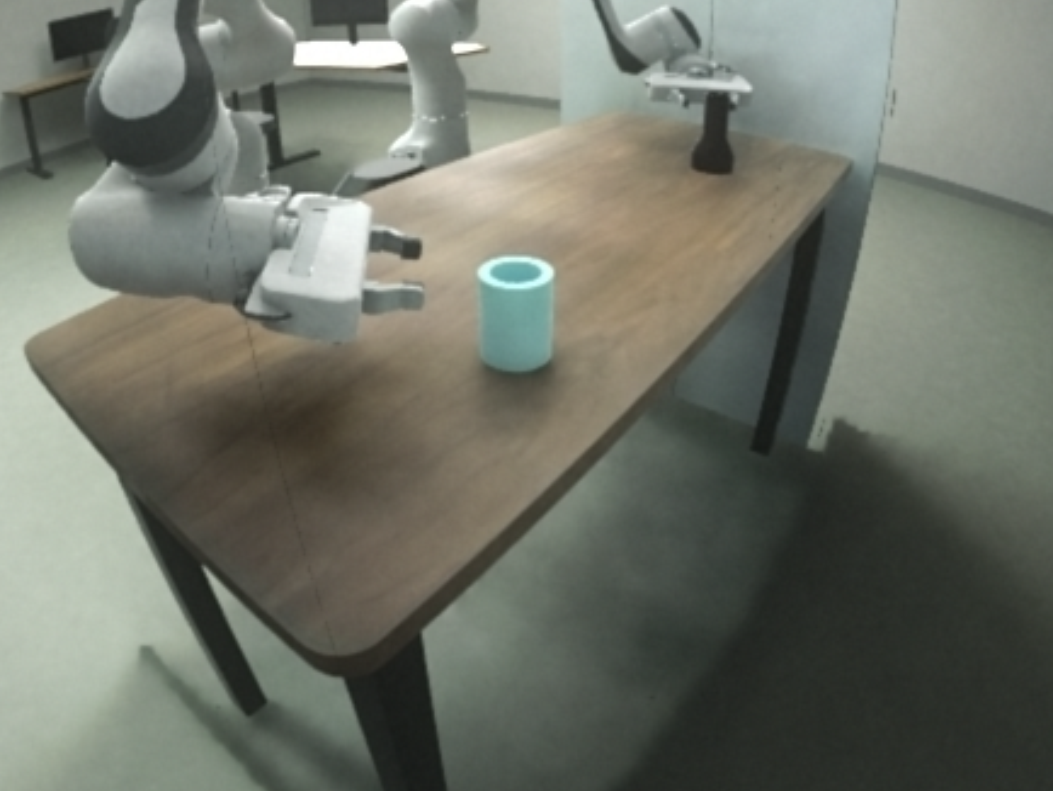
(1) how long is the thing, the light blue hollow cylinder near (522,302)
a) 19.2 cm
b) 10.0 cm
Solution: b
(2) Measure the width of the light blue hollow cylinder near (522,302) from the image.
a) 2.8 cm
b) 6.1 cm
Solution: b
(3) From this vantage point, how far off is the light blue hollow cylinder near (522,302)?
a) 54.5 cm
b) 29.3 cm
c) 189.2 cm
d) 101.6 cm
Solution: a
